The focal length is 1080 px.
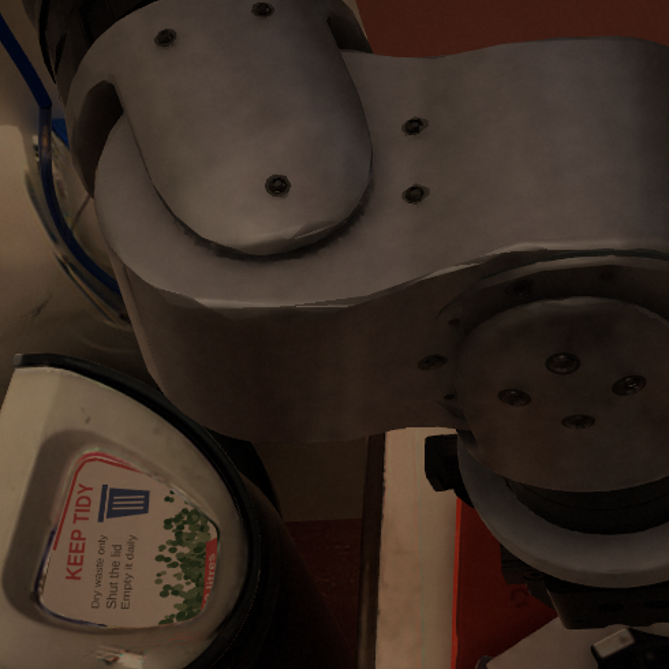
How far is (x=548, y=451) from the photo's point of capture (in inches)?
7.45

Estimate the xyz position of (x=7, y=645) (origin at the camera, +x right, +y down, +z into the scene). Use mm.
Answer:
(-233, 221, 742)

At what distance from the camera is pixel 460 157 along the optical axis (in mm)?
167

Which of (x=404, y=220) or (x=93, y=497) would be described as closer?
(x=404, y=220)

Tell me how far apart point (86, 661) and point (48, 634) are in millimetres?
35

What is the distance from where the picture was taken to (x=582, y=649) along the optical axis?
375 millimetres

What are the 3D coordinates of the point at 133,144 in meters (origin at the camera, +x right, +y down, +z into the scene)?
(-0.033, -0.031, 0.177)

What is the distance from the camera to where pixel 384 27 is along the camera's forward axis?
1.835m

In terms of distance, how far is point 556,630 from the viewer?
381mm

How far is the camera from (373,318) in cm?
16.3

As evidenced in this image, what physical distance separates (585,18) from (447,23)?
217mm

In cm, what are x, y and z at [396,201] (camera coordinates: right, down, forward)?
(0.9, -2.0, 16.7)

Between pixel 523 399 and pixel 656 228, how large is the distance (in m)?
0.035

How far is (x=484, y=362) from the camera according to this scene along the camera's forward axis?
171 millimetres

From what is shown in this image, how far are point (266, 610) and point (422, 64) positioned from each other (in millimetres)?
730

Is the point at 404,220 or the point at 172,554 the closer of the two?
the point at 404,220

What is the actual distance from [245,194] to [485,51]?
0.153 feet

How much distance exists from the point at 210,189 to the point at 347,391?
40 mm

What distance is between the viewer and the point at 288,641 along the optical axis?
2.892 feet

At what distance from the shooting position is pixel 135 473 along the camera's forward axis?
86.7 centimetres
